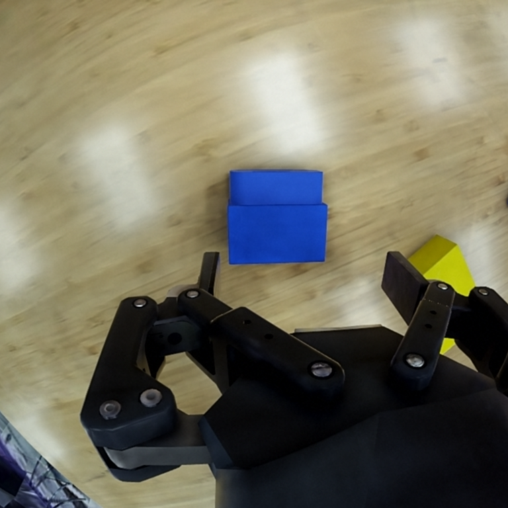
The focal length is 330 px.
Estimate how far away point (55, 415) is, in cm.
27.6
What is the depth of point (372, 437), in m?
0.038
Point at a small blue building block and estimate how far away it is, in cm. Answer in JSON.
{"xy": [262, 211], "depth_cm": 20.0}
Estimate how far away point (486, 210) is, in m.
0.249
